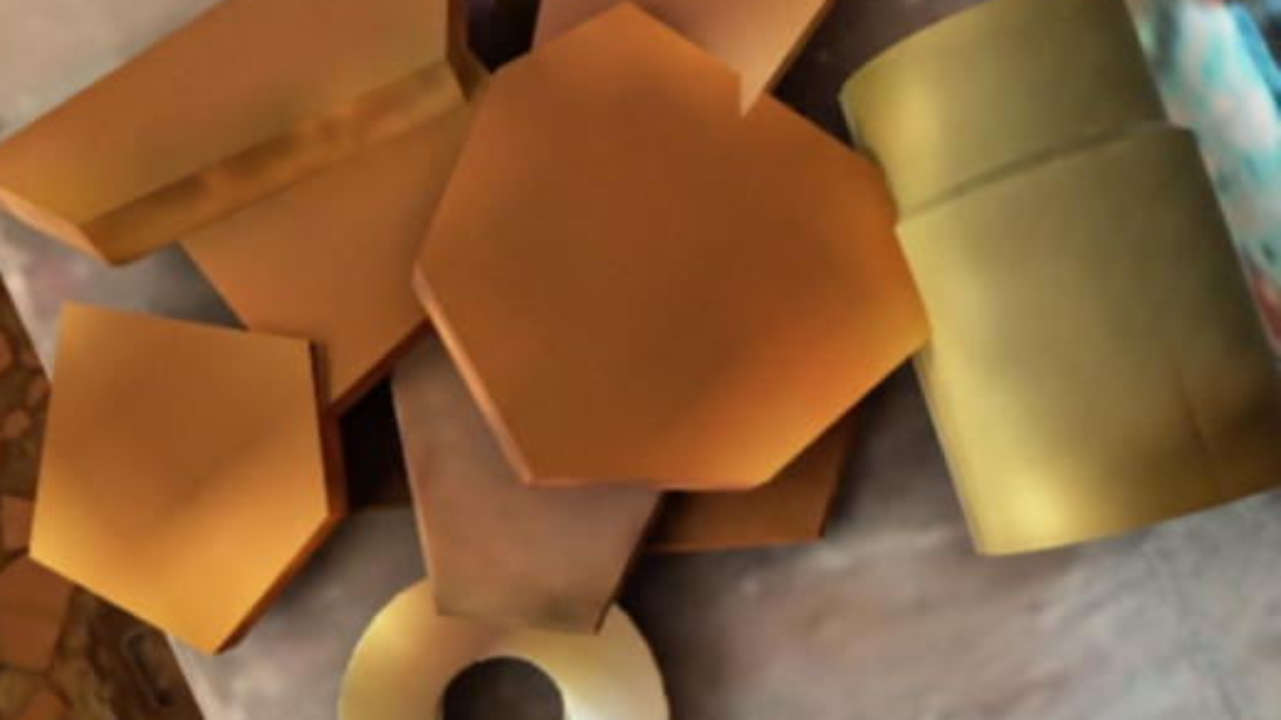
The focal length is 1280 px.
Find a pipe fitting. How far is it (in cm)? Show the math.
Location: (1069, 152)
Edges: (977, 5), (1150, 524)
Size in the image = sqrt((1150 - 977)**2 + (524 - 5)**2) = 547 px
Physical size ~ 6.7 cm
Distance = focal length * physical size / size in the image = 1280 * 6.7 / 547 = 15.7 cm
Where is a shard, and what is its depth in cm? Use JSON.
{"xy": [340, 55], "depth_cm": 17.4}
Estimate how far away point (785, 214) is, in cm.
16.8
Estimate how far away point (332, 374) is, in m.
0.17
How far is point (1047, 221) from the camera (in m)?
0.15
